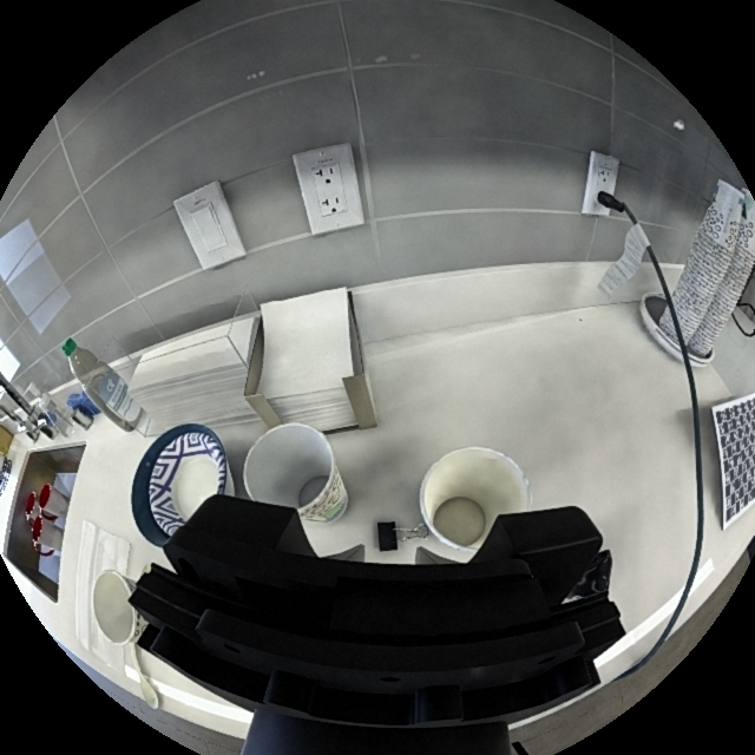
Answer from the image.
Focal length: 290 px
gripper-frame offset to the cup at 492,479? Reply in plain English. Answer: Go 9.4 cm right, 3.0 cm down and 10.9 cm forward.
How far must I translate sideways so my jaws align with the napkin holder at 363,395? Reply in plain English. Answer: My estimate is 3.6 cm left.
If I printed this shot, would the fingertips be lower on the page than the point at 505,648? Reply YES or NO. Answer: NO.
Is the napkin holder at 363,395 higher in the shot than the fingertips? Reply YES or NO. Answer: YES.
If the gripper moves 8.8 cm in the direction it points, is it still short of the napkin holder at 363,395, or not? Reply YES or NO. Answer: YES
